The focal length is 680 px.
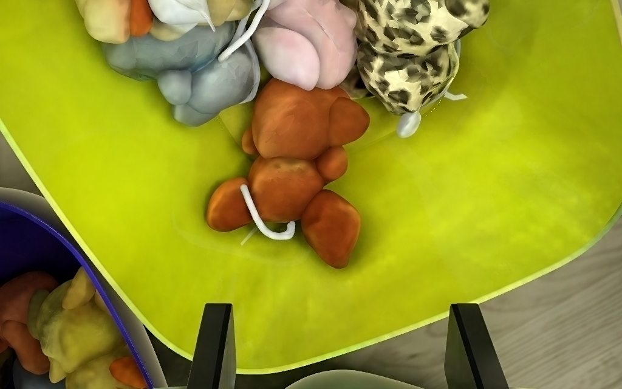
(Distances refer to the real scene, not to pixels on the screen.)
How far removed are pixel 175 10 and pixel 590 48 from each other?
0.139 meters

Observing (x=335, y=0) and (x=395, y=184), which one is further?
(x=395, y=184)

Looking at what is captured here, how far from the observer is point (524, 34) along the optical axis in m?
0.259

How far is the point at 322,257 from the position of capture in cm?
28.7

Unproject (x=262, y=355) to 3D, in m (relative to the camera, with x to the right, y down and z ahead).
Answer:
(-0.019, 0.065, 0.275)

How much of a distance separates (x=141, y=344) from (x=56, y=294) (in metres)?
0.056

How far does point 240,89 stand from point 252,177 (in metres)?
0.038

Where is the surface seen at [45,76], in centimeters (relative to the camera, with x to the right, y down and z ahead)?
(-9.7, -4.3, 24.8)

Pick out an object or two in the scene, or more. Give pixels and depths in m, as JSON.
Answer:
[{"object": "orange-brown plush animal", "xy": [294, 161], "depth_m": 0.280}, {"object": "pink plush animal", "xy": [307, 57], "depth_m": 0.256}]

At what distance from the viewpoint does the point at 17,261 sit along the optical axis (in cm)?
34.2

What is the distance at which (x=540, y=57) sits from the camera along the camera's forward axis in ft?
0.844

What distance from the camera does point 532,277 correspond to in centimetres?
24.9

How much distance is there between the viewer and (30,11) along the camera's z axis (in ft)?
0.793

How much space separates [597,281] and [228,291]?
0.189 m

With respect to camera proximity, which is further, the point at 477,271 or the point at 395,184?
the point at 395,184

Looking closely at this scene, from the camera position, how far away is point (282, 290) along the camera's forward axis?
29.5 centimetres

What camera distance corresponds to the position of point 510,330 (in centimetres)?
36.1

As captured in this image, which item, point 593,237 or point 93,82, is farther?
point 93,82
